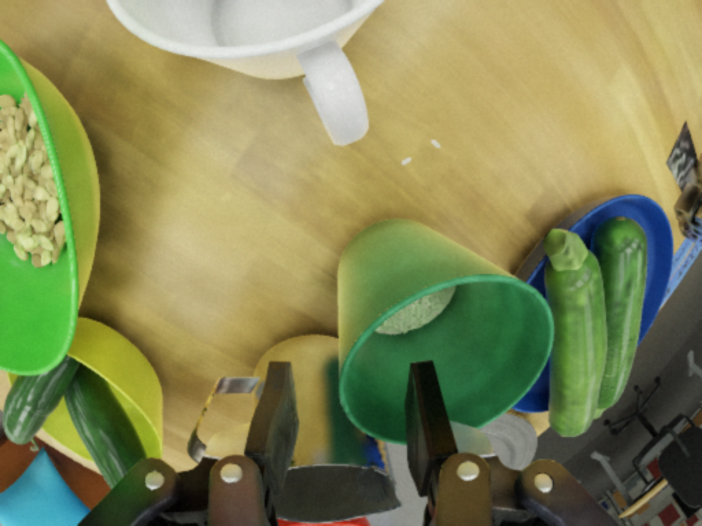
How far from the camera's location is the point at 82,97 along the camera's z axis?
0.375ft

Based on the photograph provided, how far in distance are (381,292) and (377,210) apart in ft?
0.25

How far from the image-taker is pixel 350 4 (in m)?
0.11

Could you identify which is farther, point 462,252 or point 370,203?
point 370,203

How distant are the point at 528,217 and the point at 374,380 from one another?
126mm

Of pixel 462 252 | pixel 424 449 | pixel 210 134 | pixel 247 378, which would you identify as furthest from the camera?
pixel 247 378

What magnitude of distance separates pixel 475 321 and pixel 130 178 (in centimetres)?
18.1

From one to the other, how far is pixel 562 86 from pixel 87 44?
0.827ft

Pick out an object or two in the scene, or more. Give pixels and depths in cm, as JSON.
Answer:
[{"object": "large green zucchini", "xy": [572, 317], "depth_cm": 15.1}, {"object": "seeds", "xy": [15, 186], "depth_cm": 10.8}, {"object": "light green bowl", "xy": [41, 291], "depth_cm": 13.0}, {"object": "green cup", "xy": [488, 332], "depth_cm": 13.6}]

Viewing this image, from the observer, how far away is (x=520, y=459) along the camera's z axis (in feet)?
0.95

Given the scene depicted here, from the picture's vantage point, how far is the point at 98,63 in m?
0.11

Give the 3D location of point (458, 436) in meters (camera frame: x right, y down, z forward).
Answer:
(0.028, 0.045, 0.076)

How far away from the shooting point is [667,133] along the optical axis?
158 millimetres

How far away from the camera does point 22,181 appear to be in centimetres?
10.8

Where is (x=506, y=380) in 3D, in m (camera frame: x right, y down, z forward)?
(0.063, 0.047, 0.119)

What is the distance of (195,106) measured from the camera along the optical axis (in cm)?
12.8

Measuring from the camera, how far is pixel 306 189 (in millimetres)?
153

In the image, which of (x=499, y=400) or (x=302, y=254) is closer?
(x=499, y=400)
